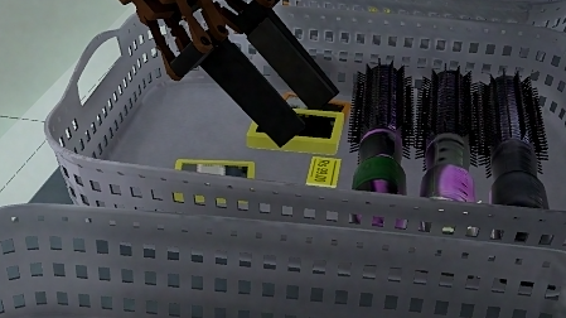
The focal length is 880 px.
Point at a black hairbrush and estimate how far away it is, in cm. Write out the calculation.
Location: (380, 133)
Opposite edges: (349, 122), (414, 129)
Size in the image = √((414 - 349)² + (129 - 122)²) = 65 px
Real size ≈ 4.5 cm
Distance from the camera = focal length · real size / size in the image = 880 · 4.5 / 65 = 60.9 cm
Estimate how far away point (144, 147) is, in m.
0.634
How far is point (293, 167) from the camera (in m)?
0.609
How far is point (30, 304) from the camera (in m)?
0.463
